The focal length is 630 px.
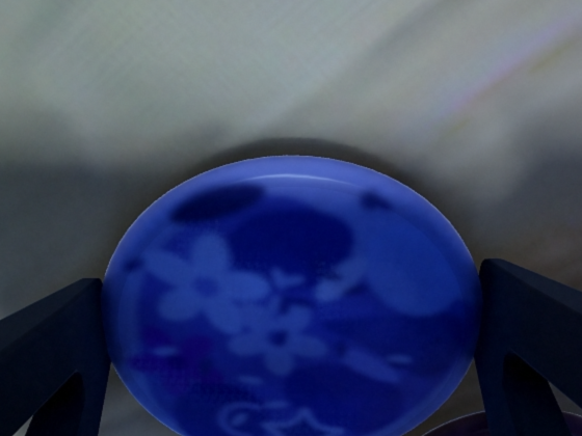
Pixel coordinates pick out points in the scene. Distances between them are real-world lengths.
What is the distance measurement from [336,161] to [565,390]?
3.8cm

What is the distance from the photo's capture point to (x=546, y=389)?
8.4 centimetres

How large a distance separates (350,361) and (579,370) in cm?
3.8

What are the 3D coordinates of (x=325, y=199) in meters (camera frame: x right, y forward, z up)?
(0.005, 0.083, 0.002)

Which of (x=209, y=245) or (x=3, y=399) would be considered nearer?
(x=3, y=399)

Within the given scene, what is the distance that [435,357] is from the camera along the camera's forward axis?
0.316 ft

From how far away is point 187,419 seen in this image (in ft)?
0.338

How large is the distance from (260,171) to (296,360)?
32 mm

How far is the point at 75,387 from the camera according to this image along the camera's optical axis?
0.277 ft

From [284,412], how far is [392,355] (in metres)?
0.021

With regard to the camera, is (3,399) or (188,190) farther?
(188,190)

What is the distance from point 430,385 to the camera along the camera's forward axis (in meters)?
0.099

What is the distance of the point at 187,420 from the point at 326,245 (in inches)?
1.61

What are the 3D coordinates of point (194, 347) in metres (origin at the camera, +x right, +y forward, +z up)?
(-0.015, 0.095, -0.020)

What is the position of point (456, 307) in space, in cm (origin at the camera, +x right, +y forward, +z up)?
(2.4, 9.2, -1.3)

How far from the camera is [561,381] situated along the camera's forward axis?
0.069 metres

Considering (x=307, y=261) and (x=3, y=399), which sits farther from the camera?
(x=307, y=261)

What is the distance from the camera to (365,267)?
3.46 inches

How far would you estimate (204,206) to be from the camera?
0.083 meters

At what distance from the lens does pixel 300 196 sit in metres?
0.083

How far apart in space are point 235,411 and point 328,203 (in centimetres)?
4.1
